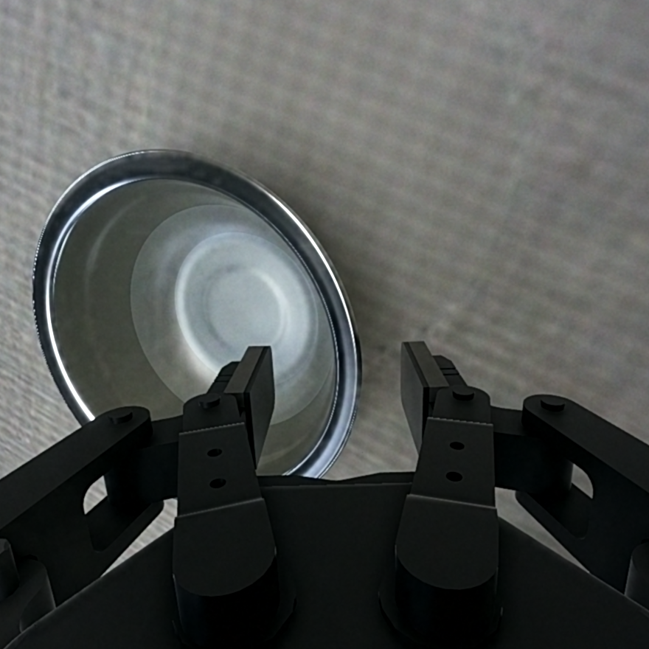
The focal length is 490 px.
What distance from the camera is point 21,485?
8.6cm

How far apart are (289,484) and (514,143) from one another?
5.28 inches

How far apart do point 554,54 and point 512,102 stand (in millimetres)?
17

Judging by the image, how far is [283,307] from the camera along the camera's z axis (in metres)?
0.208

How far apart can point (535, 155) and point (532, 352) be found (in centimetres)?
7.0

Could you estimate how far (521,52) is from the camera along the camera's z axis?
0.151 meters

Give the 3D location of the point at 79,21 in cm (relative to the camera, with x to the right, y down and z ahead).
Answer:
(-10.1, -12.6, 20.2)

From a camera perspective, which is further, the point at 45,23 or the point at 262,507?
the point at 45,23

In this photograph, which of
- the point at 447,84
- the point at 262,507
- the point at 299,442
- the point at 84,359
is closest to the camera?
the point at 262,507

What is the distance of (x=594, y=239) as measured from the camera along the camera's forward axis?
0.524 feet

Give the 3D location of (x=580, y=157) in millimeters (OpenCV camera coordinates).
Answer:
(83, -54, 154)

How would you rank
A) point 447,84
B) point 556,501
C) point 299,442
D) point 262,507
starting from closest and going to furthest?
point 262,507, point 556,501, point 447,84, point 299,442

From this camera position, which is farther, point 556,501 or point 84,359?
point 84,359

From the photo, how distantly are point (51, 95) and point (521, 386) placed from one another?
0.236 m

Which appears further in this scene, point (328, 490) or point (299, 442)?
point (299, 442)

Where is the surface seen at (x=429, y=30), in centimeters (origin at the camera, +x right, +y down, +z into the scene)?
(3.5, -9.7, 15.8)

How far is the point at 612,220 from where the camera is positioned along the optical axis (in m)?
0.156

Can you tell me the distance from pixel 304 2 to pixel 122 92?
8.7cm

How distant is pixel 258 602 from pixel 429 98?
0.160 metres

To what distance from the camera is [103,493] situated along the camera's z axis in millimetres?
294

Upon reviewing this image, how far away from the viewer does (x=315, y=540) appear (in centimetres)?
7.2

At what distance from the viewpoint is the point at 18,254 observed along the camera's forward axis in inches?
10.11

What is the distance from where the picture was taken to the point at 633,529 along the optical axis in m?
0.081
